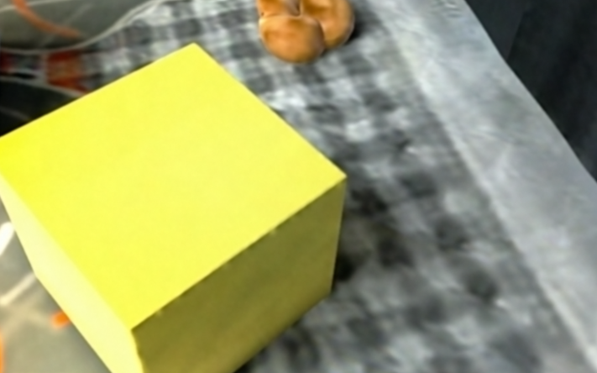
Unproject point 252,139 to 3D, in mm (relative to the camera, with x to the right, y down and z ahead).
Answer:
(-11, -12, 179)

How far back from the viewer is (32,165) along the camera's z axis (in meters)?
0.171

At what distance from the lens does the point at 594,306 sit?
219 mm

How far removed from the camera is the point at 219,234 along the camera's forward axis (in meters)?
0.161

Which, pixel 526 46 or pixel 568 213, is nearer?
pixel 568 213

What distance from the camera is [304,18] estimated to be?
281mm

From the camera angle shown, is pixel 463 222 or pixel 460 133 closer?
pixel 463 222

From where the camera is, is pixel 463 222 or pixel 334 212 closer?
pixel 334 212

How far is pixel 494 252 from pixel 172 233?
0.373 ft

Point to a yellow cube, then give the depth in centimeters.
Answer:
(212, 216), 16.4 centimeters

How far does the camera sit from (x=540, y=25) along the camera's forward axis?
53.7 cm

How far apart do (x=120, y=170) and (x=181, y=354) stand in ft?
0.147

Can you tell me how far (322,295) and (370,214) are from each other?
1.44 inches

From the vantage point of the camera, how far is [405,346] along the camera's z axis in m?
0.209

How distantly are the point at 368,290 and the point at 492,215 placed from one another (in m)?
0.052

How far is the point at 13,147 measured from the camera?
0.174 m

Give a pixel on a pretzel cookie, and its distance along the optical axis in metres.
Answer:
(317, 14), 0.285 metres

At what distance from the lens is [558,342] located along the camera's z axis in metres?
0.211

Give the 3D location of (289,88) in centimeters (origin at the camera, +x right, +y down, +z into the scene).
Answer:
(-0.3, -3.7, 26.9)
